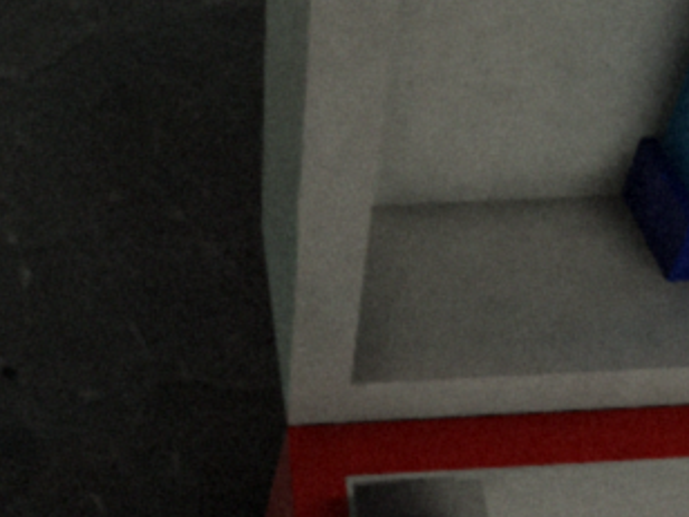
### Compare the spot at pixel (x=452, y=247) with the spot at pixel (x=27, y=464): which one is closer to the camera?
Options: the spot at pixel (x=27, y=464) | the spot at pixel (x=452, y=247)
the spot at pixel (x=452, y=247)

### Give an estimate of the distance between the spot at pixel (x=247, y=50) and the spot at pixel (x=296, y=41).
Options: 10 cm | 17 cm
17 cm

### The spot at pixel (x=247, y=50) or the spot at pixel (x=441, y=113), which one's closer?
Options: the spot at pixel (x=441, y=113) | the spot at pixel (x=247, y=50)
the spot at pixel (x=441, y=113)

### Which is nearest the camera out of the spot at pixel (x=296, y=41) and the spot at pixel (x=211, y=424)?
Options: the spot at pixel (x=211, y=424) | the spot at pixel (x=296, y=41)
the spot at pixel (x=296, y=41)

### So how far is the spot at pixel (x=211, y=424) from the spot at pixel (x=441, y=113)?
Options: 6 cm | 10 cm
10 cm

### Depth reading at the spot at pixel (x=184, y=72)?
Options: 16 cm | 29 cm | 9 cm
29 cm

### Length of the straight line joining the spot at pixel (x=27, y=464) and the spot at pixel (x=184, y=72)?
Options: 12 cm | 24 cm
12 cm

